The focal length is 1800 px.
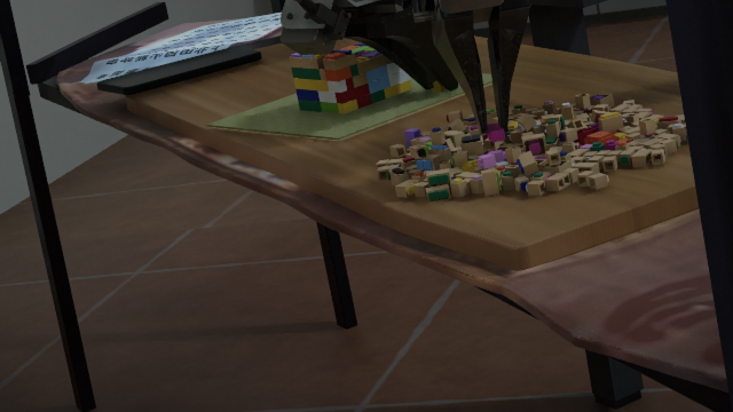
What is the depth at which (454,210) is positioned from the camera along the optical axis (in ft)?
3.940

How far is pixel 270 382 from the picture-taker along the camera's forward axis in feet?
7.684

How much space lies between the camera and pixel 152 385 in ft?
7.948

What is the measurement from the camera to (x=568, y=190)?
1.194 meters

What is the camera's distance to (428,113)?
149.4 centimetres

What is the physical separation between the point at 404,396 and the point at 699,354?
1.309 metres

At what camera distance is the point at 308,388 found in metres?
2.295

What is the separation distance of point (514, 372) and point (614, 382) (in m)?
0.206

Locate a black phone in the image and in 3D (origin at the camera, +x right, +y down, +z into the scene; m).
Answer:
(228,58), at (-0.144, -0.153, 1.873)

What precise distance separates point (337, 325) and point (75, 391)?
0.376 m

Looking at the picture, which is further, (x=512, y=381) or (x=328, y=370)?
(x=328, y=370)

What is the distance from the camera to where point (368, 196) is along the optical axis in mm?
1276

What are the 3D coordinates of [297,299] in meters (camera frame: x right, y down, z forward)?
(-0.102, 0.138, 2.653)

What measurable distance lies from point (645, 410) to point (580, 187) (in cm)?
87.5

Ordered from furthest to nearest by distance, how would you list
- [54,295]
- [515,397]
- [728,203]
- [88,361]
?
[88,361], [54,295], [515,397], [728,203]

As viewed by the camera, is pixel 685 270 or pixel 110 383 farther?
pixel 110 383

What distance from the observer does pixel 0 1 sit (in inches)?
85.78

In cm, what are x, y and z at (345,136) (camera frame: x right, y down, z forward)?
(-1.7, -5.6, 145.9)
